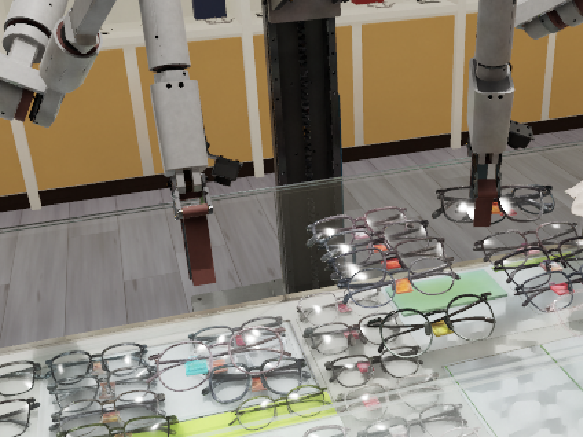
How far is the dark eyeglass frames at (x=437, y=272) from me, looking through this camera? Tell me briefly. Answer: Roughly 88.6 centimeters.
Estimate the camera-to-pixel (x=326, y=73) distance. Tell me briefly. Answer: Around 156.8 centimeters.
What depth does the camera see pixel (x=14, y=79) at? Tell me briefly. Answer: 96.1 centimeters or so.
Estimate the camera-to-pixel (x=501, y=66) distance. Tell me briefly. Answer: 83.9 centimeters.
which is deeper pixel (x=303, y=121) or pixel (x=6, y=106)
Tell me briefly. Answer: Pixel (x=303, y=121) is the more distant one.
